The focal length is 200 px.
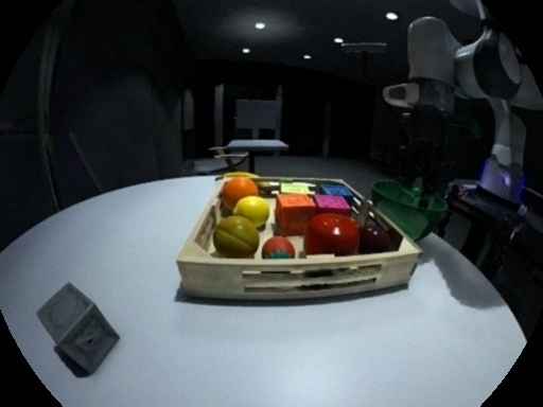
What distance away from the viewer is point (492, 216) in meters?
0.272

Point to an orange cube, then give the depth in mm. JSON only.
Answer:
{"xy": [287, 223], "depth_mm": 311}

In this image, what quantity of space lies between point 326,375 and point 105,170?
1264mm

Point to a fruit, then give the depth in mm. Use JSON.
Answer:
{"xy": [239, 239], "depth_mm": 227}

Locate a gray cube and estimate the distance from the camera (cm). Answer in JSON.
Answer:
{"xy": [77, 319], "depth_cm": 8.4}

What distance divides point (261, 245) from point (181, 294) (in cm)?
13.6

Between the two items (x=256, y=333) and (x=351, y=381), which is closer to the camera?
(x=351, y=381)

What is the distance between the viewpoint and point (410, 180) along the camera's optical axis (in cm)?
31.8

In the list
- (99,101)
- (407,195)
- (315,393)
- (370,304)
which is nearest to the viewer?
(315,393)

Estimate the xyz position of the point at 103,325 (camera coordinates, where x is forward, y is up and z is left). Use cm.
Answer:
(10.9, -10.9, 14.9)

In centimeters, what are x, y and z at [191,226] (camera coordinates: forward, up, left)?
(34.1, -4.1, 14.4)

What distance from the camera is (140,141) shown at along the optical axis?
1390 millimetres

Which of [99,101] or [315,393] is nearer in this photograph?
[315,393]

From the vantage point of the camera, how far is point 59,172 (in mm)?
459

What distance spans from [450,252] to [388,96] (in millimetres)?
307

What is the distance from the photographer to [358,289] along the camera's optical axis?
205 mm

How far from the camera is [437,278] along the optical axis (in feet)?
0.699

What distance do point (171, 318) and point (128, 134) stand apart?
4.880ft

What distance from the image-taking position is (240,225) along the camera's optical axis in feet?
0.770

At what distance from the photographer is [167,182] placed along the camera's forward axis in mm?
572
